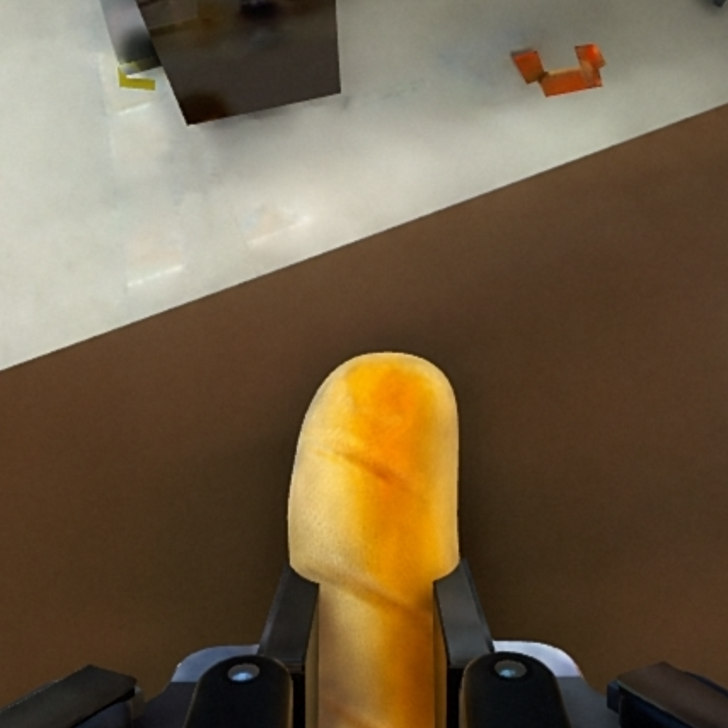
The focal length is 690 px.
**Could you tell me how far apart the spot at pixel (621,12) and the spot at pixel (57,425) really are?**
around 1348 millimeters

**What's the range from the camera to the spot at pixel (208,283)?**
around 1074 millimeters

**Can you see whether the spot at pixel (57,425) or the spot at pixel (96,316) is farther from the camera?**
the spot at pixel (96,316)

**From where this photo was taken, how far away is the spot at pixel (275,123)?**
around 1155 millimeters

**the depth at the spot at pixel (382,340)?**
around 175 millimeters

